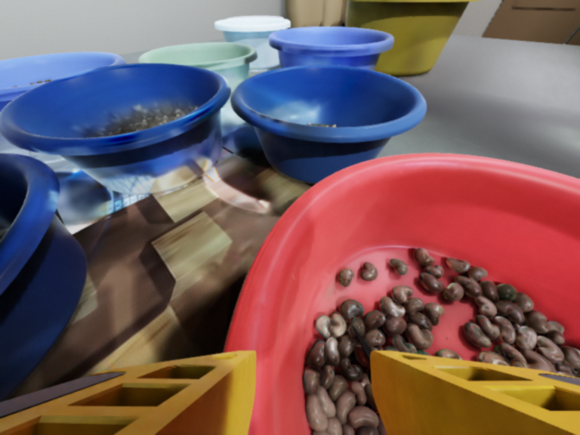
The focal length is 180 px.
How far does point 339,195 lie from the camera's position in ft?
0.678

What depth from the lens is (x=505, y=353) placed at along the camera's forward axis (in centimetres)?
22.5

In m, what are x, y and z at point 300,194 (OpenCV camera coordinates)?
(0.024, -0.054, 0.424)

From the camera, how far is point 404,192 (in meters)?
0.262

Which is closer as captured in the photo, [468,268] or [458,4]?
[468,268]

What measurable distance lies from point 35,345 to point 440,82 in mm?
1545

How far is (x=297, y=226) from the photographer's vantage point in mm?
169

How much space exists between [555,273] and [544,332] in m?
0.078

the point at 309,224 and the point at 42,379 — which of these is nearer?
the point at 309,224

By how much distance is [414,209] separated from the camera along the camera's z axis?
0.283 m

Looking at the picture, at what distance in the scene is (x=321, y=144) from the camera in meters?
0.326

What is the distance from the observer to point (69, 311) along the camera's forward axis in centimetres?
25.4

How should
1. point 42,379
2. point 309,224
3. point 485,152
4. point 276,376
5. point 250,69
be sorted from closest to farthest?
point 276,376
point 309,224
point 42,379
point 485,152
point 250,69

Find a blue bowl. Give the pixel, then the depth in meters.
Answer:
(71, 106), 0.439 meters

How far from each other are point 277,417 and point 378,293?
0.222 metres

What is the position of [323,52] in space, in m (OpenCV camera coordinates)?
(0.100, -0.492, 0.539)

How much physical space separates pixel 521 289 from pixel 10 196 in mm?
818

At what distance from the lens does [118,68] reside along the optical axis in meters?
0.490
